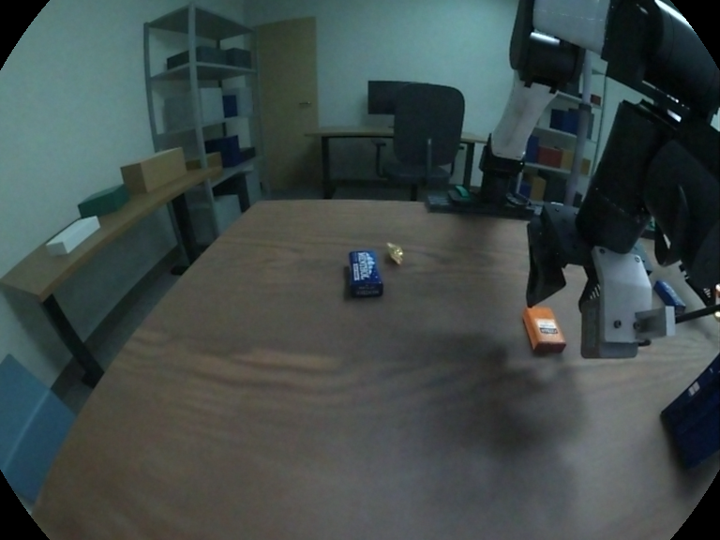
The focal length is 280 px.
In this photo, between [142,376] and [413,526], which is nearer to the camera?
[413,526]

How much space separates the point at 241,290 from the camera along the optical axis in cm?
35.6

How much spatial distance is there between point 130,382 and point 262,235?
1.105 feet

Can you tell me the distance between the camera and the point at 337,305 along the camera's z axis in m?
0.332

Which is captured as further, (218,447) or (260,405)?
(260,405)

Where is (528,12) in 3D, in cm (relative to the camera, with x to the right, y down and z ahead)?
(19.7, -30.1, 19.0)

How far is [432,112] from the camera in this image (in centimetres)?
153.5

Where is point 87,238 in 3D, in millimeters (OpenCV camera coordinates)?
(-977, -113, 678)

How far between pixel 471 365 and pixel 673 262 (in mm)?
206

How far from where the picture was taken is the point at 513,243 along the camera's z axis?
46.6 centimetres

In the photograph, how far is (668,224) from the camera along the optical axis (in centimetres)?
7.9

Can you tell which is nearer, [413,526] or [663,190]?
[663,190]

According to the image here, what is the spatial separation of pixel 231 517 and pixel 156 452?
90 millimetres

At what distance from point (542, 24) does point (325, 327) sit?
0.427m

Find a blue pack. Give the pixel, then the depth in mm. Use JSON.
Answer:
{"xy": [366, 281], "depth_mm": 331}

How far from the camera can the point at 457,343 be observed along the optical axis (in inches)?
10.92

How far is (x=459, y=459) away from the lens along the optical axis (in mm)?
174

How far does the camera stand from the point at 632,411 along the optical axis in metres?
0.169

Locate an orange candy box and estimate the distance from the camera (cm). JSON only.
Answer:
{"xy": [543, 331], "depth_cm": 26.2}
